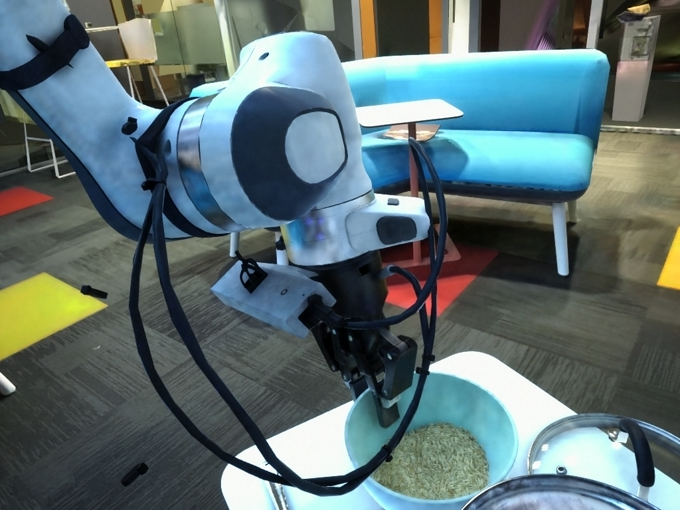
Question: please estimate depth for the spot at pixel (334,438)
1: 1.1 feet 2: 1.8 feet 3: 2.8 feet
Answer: 2

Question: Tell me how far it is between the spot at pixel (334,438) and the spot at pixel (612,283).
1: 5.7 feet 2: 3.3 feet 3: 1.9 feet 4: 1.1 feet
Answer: 1

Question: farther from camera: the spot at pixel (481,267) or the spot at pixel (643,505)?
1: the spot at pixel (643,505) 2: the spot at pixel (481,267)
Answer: 2

